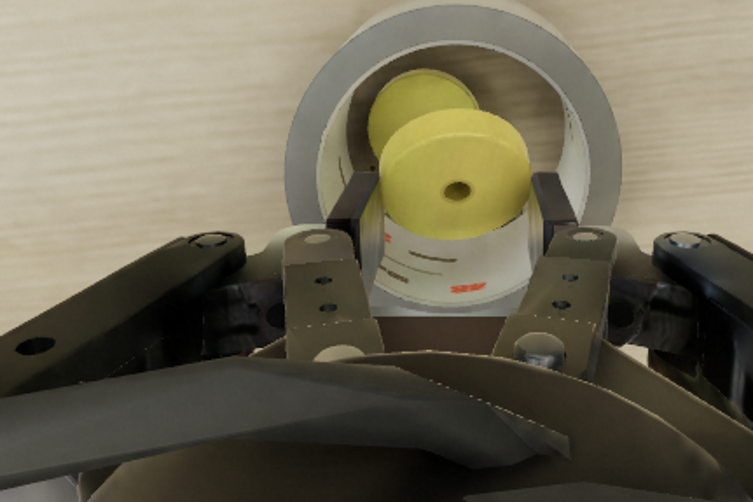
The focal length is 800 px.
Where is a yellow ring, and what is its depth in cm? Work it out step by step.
Pixel: (442, 154)
Edges: (379, 174), (532, 174)
Span in pixels = 532 − 379 = 153 px
Actual span ≈ 3.6 cm
Depth = focal length × actual span / span in pixels = 800 × 3.6 / 153 = 18.8 cm
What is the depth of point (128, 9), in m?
0.253
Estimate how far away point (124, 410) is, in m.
0.043
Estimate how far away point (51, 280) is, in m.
0.277
